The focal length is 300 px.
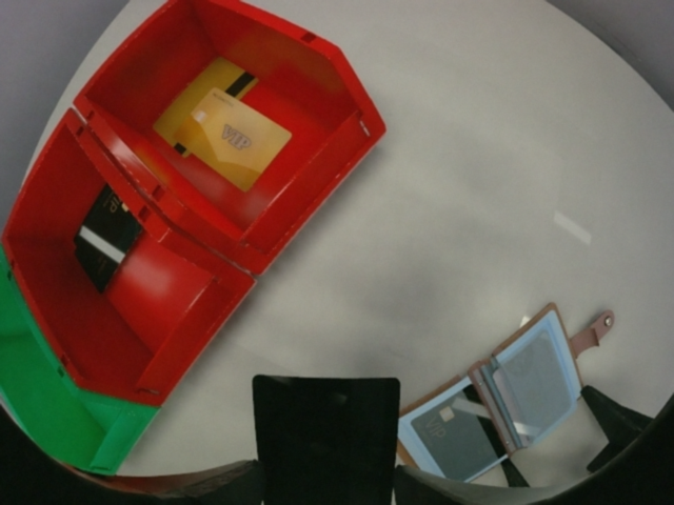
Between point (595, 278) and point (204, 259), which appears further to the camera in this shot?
point (595, 278)

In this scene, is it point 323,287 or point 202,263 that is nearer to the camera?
point 202,263

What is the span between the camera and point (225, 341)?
0.651 ft

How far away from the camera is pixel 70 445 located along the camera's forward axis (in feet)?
0.474

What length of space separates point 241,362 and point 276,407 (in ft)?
0.363

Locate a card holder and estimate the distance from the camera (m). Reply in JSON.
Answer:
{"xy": [427, 425], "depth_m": 0.186}

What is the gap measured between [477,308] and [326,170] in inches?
5.53

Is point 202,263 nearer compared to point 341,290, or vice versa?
point 202,263

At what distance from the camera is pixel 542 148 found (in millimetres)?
204

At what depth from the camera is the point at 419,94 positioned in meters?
0.208

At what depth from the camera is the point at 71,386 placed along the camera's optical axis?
0.390 feet

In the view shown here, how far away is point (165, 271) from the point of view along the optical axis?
199 mm

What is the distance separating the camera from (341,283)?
20.0 cm

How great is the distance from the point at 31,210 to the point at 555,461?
0.500m

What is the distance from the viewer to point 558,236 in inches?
7.82

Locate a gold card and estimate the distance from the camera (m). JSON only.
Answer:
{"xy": [225, 69], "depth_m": 0.208}

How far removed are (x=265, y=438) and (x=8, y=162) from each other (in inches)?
18.54

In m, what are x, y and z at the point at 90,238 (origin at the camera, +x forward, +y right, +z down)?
(0.195, -0.210, -0.012)

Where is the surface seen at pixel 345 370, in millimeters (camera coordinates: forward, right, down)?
(196, 6, 81)

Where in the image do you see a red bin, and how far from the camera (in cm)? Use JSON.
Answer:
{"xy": [265, 220], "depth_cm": 15.7}
